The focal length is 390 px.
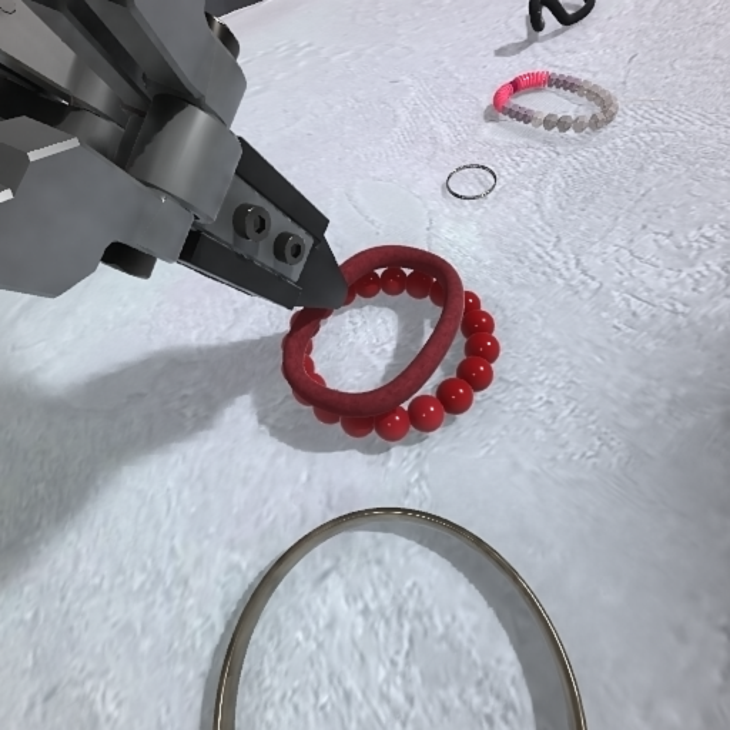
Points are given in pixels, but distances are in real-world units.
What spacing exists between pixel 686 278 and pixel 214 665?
0.16 metres

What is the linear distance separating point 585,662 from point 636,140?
19.4cm

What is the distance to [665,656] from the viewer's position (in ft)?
0.23

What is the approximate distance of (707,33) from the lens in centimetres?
20.1

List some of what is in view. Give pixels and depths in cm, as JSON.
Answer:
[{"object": "bronze bangle", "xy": [428, 521], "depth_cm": 8.3}, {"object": "red bead bracelet", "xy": [469, 382], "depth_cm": 10.1}, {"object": "black hair tie", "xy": [538, 17], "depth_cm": 21.2}, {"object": "dark red hair tie", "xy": [297, 378], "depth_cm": 9.9}]

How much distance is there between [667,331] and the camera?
110mm

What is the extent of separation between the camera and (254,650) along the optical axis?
0.08m

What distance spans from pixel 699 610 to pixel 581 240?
0.382 ft

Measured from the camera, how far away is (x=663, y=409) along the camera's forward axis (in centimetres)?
9.7

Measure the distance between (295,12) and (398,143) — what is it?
332mm

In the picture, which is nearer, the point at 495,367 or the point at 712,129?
the point at 495,367

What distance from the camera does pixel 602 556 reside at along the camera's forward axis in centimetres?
8.1

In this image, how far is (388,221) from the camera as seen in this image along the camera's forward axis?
0.531 feet

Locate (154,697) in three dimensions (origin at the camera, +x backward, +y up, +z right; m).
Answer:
(-0.080, -0.068, -0.043)

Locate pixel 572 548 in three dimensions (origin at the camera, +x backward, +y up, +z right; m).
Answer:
(-0.083, -0.039, 0.044)

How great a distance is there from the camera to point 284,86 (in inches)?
10.52

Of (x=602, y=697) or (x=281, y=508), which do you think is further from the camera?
(x=281, y=508)

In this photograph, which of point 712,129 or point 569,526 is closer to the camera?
point 569,526
